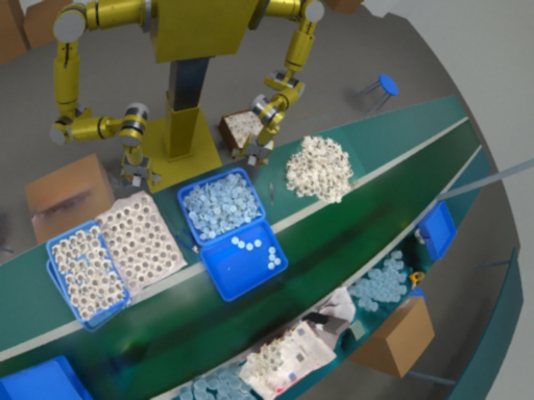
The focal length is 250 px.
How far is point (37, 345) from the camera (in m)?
0.620
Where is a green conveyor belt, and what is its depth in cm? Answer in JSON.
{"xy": [217, 331], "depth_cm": 94.4}
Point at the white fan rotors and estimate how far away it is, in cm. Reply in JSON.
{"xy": [78, 250], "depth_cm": 75.6}
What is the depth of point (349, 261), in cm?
126.6
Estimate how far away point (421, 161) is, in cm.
177.7
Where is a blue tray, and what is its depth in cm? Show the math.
Location: (242, 271)
Endpoints: (210, 276), (278, 242)
Size in the image = sqrt((278 - 210)^2 + (276 - 242)^2) = 76 px
True size: about 33.3 cm
Distance from the camera = focal length * true size / size in the image = 250 * 33.3 / 76 = 109.5 cm
